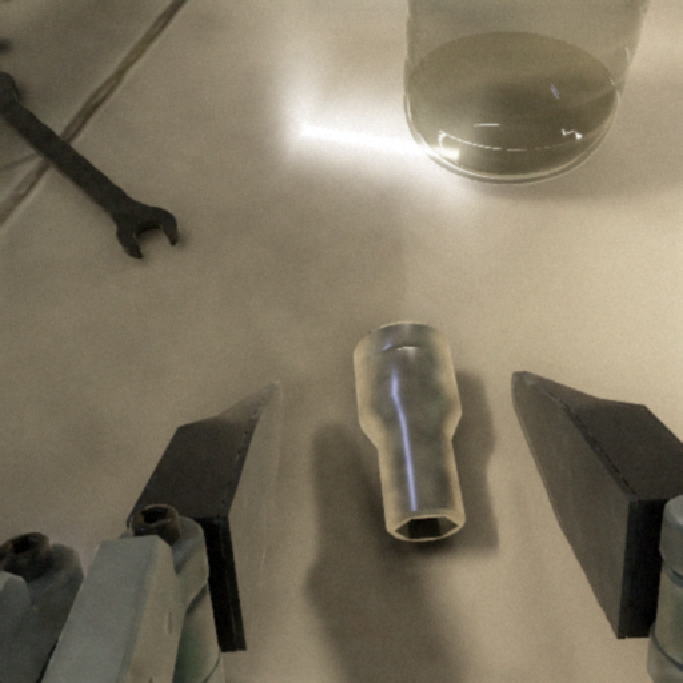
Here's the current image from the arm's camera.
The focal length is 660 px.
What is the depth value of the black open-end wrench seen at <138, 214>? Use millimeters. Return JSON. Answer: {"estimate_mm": 189}
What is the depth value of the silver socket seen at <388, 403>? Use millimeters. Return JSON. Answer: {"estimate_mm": 129}
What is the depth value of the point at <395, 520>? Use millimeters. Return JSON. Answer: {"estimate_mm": 120}
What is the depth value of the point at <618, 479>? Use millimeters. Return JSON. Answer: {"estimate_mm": 83}
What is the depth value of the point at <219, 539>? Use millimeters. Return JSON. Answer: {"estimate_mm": 81}
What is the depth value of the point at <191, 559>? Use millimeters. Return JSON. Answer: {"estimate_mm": 72}
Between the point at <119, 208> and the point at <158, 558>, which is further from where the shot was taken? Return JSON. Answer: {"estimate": "point at <119, 208>"}
